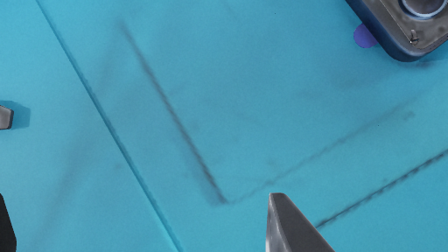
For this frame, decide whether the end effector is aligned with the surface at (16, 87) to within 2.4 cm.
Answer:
No
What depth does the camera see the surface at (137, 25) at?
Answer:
Looking through the camera, the surface at (137, 25) is about 16.2 cm away.
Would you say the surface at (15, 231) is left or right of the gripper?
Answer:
Relative to the gripper, the surface at (15, 231) is on the left.
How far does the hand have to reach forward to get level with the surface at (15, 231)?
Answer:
The gripper's remaining advance to be level with the surface at (15, 231) is 4.3 cm.
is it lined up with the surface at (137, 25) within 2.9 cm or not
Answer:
Yes
